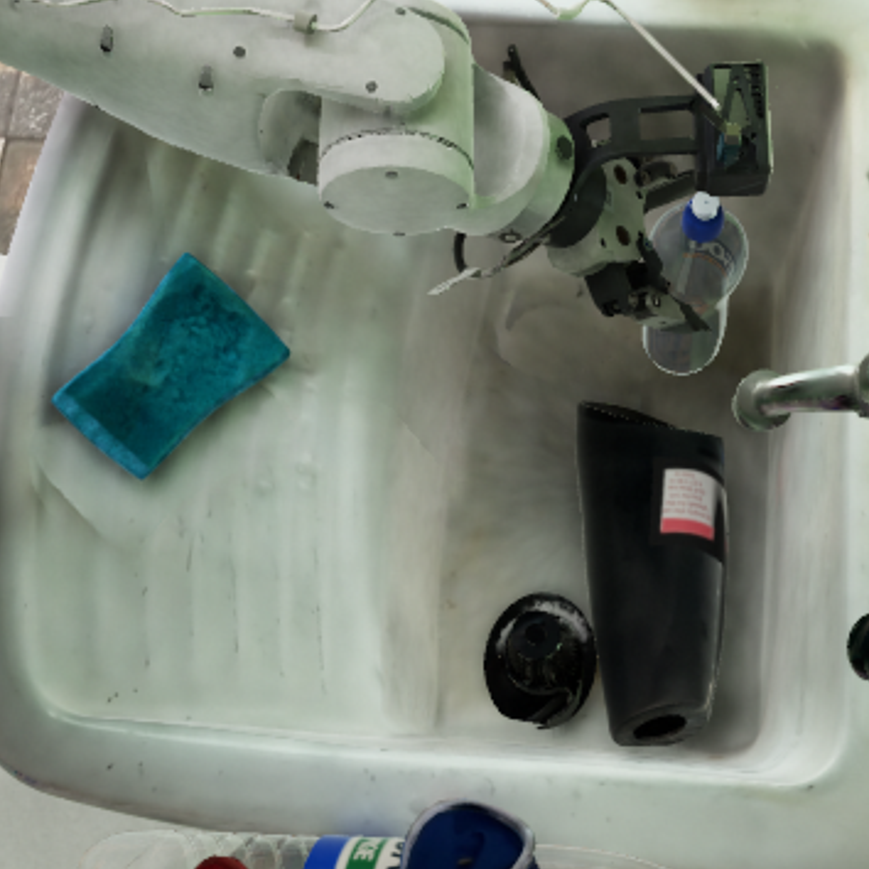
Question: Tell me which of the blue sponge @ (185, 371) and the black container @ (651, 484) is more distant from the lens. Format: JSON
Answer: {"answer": "black container"}

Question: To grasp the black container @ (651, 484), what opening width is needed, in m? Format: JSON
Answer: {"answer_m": 0.096}

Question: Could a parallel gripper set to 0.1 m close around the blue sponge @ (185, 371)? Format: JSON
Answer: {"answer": true}

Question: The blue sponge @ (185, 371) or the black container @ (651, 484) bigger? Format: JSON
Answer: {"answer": "black container"}

